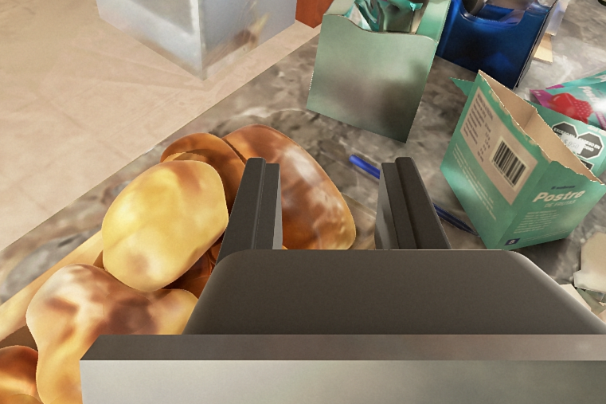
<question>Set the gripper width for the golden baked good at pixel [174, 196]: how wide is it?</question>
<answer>It measures about 100 mm.</answer>
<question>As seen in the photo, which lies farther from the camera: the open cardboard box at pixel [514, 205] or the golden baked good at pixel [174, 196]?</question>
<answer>My answer is the open cardboard box.</answer>
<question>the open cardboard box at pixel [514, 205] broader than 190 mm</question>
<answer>Nope</answer>
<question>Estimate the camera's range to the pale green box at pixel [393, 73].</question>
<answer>Looks like 484 mm.</answer>
